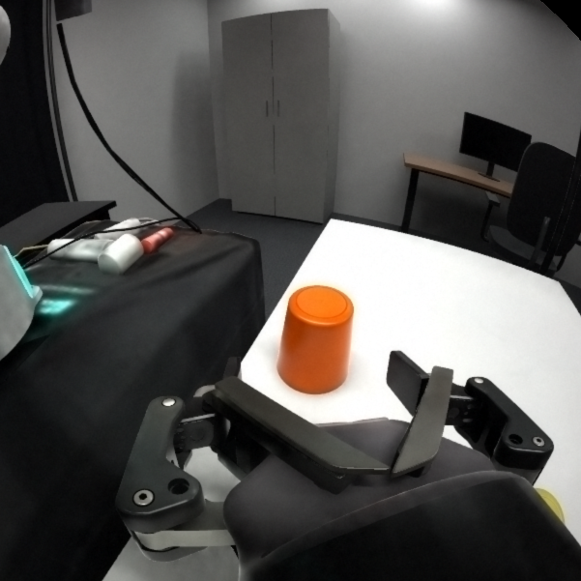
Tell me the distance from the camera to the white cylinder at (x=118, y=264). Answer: 327 mm
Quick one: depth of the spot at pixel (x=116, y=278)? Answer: 330 mm
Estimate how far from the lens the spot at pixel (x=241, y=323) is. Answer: 425 mm
